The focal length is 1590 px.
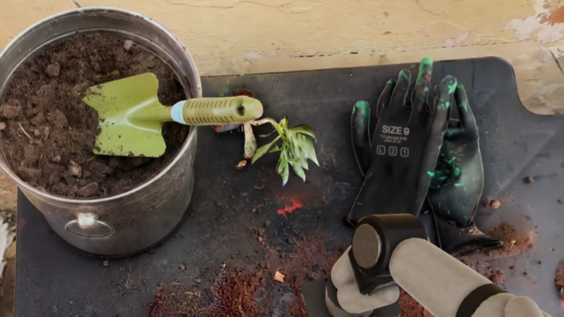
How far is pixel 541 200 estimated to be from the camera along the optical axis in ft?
6.43

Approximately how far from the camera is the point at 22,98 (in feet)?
6.09

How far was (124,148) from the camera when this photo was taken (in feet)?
6.03

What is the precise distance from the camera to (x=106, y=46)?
1882mm

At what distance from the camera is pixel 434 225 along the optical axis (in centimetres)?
194.7

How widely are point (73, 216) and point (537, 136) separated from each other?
1.960ft

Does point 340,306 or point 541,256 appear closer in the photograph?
point 340,306

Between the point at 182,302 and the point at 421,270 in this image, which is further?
the point at 182,302

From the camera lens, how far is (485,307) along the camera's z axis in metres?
1.49

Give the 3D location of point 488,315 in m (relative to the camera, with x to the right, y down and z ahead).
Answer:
(0.193, 0.147, 1.485)

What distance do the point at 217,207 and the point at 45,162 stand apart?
0.24 m

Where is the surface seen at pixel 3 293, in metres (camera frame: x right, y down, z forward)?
(-0.473, 0.230, 2.703)

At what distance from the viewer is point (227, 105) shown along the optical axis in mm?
1707

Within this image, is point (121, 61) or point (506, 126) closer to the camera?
point (121, 61)

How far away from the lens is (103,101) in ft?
6.07

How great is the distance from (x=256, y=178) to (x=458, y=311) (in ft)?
1.73

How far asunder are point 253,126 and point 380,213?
21.3 cm
